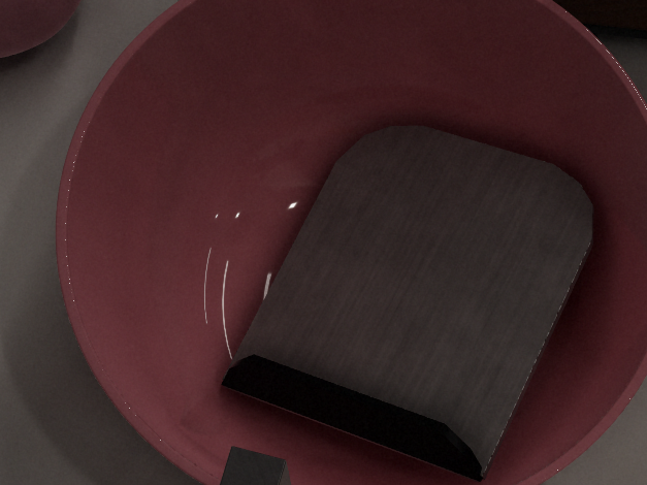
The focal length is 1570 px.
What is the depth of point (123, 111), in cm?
38.9
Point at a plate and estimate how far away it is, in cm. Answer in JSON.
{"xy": [395, 279], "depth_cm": 41.8}
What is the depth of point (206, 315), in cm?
42.7
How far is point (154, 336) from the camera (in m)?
0.410
